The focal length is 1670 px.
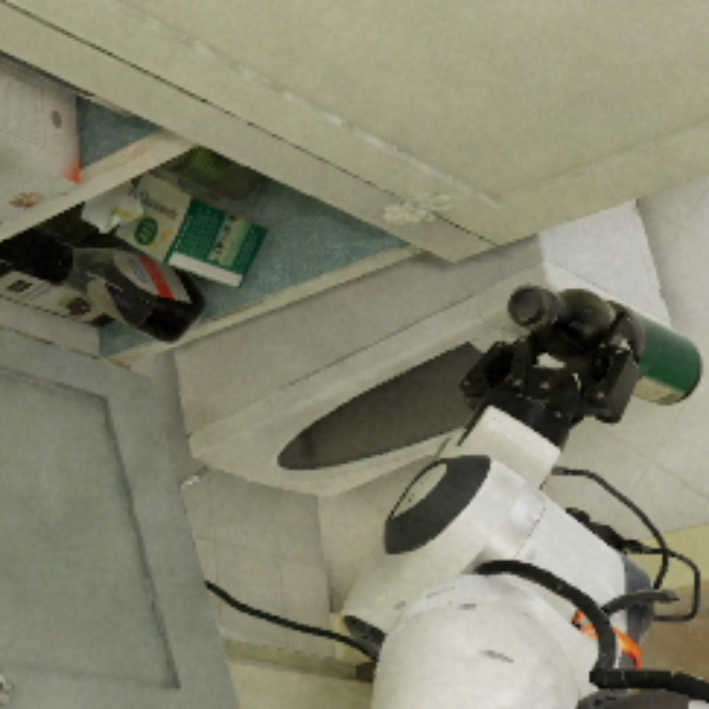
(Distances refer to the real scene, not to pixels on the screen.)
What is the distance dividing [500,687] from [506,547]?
0.987ft

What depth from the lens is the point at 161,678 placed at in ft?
4.833

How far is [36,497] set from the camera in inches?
57.92

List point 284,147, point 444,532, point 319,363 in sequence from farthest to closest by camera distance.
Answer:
point 319,363
point 284,147
point 444,532

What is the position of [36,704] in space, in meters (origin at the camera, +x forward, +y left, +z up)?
(1.322, 0.255, -0.281)

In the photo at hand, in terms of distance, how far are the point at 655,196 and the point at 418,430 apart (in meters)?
0.349

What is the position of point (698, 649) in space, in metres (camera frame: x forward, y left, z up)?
(2.077, -0.418, -0.359)

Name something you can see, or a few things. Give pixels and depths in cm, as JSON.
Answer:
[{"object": "clear bottle", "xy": [170, 310], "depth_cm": 158.9}, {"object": "dark glass bottle", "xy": [532, 307], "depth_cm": 131.7}]

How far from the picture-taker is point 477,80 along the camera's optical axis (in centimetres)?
119.5

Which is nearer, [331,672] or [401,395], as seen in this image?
[401,395]

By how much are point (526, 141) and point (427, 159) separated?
0.077 meters

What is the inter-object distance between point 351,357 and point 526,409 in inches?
15.23

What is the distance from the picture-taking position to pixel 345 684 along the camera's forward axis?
6.252 feet

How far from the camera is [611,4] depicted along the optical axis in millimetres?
1112

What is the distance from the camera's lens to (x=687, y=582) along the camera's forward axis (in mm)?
1662

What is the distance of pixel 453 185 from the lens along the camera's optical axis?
1347 millimetres

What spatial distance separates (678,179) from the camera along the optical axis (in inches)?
53.72

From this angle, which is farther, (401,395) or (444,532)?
(401,395)
